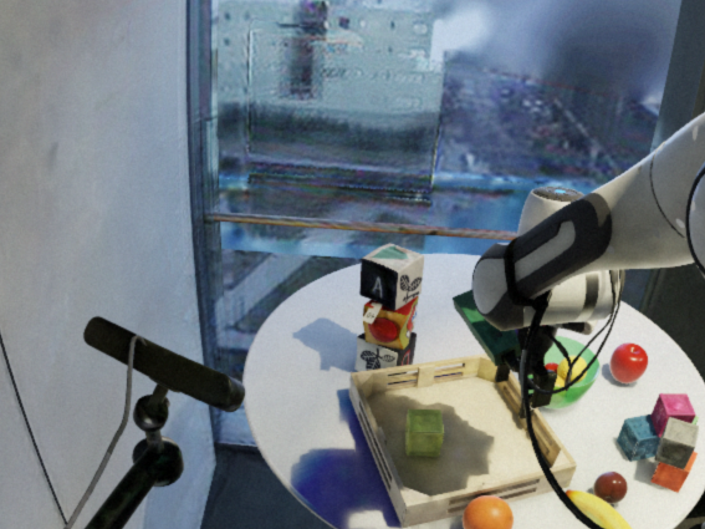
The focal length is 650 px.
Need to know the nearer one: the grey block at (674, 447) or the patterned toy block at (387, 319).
the grey block
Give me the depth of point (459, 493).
0.888 m
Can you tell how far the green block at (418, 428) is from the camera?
0.996 m
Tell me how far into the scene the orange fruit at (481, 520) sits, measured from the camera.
0.836 m
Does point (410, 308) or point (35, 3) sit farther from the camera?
point (410, 308)
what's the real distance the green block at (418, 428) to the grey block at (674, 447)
0.406 m
